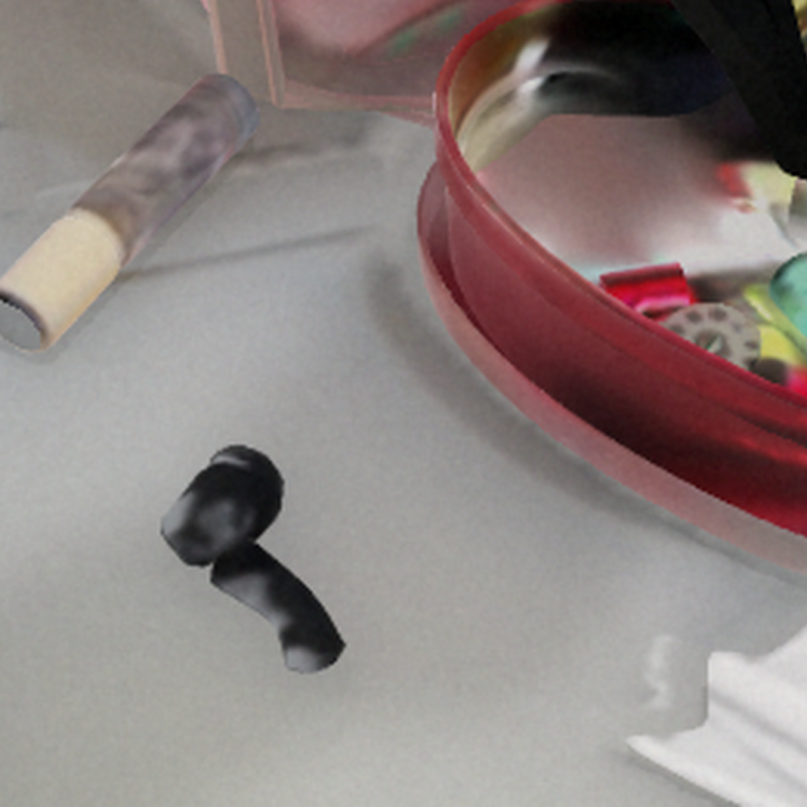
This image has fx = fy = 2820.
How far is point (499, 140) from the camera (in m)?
0.570
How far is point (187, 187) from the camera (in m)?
0.566
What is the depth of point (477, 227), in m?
0.523
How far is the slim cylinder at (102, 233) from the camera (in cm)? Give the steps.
True span ≈ 7.3 cm
Edge pixels: (0, 336), (246, 90)
Span in pixels = √((246 - 0)² + (336 - 90)²) = 348 px
Depth = focal length · true span / span in pixels = 2820 · 7.3 / 348 = 59.2 cm
